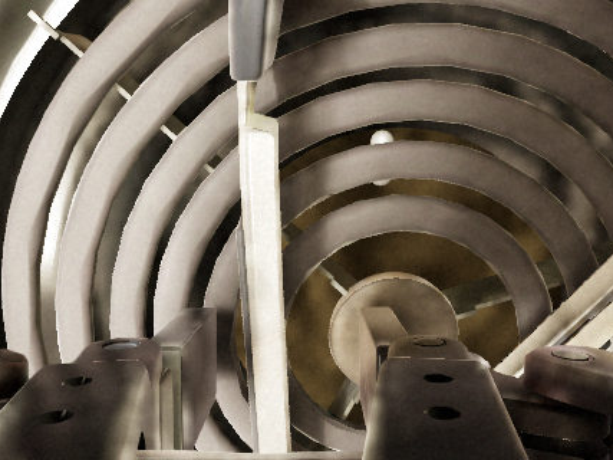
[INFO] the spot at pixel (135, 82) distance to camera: 0.131m.
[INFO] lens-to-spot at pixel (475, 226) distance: 0.125m.
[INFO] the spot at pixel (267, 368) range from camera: 0.115m.
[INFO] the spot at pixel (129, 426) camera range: 0.047m.
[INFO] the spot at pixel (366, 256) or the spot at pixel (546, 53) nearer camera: The spot at pixel (546, 53).
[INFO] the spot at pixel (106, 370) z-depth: 0.059m.
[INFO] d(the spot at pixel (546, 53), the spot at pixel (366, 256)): 0.075m.
